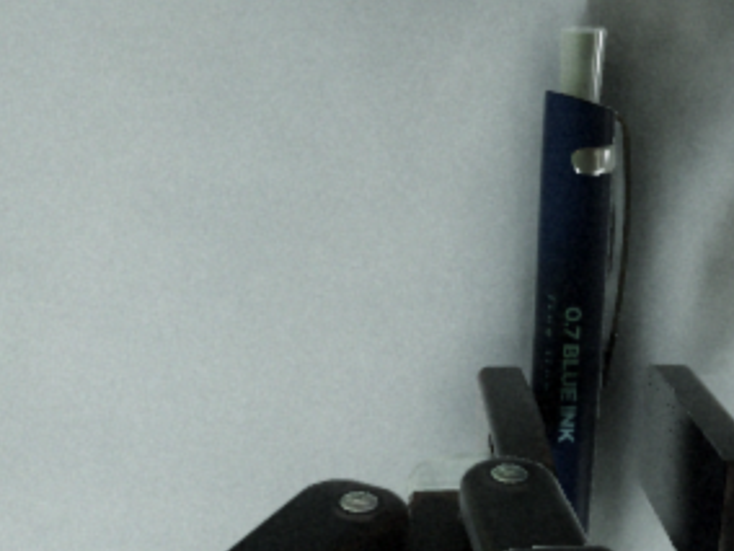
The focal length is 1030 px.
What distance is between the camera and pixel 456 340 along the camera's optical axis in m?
0.175

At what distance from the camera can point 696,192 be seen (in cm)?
16.8

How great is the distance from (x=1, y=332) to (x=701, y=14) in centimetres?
12.5

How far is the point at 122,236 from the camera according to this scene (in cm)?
17.0

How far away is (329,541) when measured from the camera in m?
0.110

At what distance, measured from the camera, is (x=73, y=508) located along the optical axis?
0.183m

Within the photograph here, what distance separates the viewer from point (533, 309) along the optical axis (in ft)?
0.547

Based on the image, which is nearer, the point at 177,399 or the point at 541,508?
the point at 541,508

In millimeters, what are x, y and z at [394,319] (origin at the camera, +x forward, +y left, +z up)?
(174, -5, -7)

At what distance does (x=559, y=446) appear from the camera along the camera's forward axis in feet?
0.548

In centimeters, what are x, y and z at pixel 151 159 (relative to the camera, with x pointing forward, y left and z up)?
(16.6, 3.5, 1.9)

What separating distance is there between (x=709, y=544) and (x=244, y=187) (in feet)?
0.288

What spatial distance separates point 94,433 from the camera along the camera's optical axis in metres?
0.179

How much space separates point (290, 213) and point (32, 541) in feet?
0.252

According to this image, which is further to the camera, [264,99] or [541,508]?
[264,99]

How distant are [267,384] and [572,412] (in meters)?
0.051
